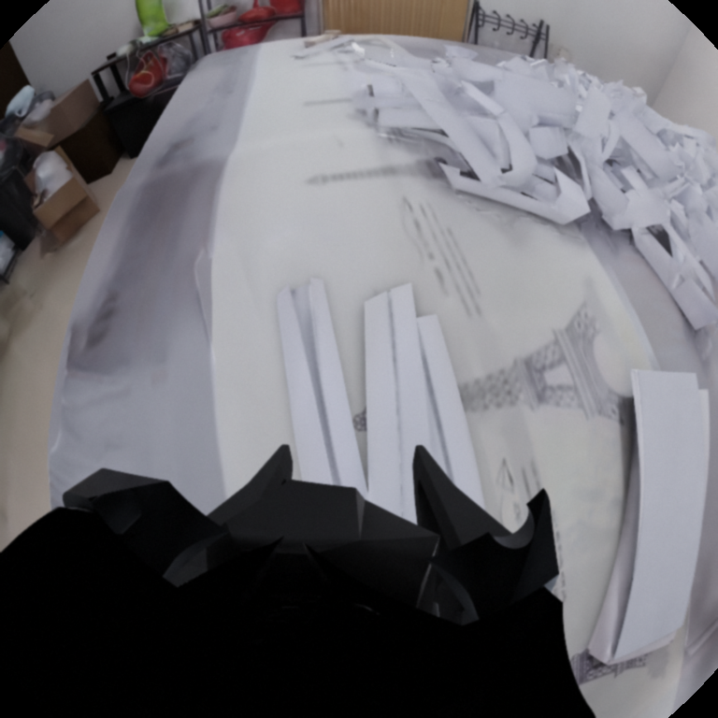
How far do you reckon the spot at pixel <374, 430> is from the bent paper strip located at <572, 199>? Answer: 35.2 centimetres
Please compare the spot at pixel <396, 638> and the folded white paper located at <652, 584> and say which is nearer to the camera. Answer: the spot at pixel <396, 638>
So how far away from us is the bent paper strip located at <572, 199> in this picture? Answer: 30.1 centimetres
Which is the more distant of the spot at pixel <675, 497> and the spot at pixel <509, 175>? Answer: the spot at pixel <509, 175>
